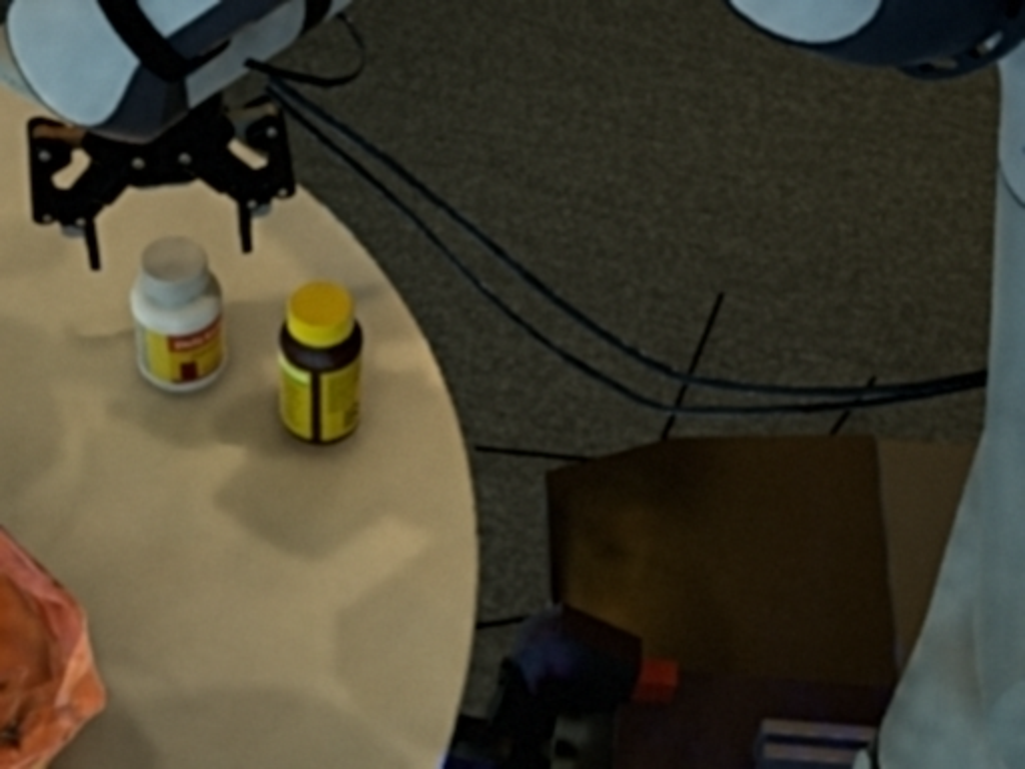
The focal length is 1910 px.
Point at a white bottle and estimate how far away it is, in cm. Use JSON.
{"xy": [195, 341], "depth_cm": 116.9}
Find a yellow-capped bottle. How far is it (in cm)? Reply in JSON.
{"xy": [327, 383], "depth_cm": 113.3}
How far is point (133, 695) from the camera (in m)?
1.064
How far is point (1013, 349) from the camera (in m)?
0.691
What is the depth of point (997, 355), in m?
0.708
